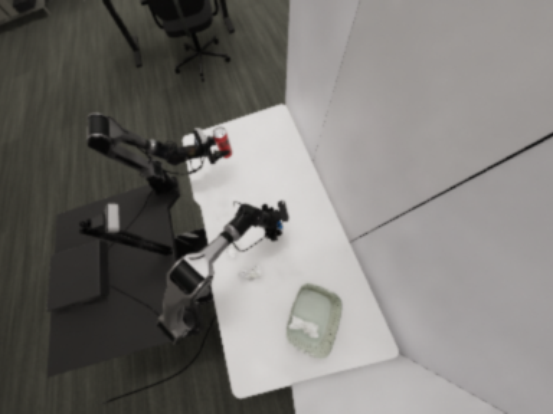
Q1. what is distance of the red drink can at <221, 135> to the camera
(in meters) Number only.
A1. 0.804

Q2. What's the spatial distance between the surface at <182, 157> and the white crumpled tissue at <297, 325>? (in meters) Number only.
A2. 0.768

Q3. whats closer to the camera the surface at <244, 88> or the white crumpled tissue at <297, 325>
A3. white crumpled tissue at <297, 325>

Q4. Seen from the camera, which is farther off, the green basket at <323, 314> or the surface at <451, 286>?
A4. green basket at <323, 314>

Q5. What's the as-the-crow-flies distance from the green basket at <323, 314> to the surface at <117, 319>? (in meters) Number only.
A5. 0.823

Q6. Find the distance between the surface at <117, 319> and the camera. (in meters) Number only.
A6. 0.780

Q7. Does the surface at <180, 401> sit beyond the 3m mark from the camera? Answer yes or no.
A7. No.

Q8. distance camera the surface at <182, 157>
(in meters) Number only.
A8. 0.789

